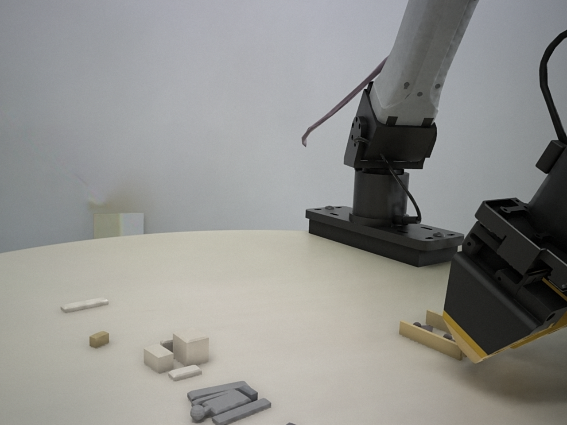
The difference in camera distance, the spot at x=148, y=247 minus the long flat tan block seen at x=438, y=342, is two hundred forty-seven millimetres.
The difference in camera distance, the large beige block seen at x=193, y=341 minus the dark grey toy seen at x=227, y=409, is fifty-four millimetres.
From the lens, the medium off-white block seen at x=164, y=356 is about three hundred forty-four millimetres away.
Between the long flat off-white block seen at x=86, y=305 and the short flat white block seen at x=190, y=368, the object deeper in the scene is the long flat off-white block.
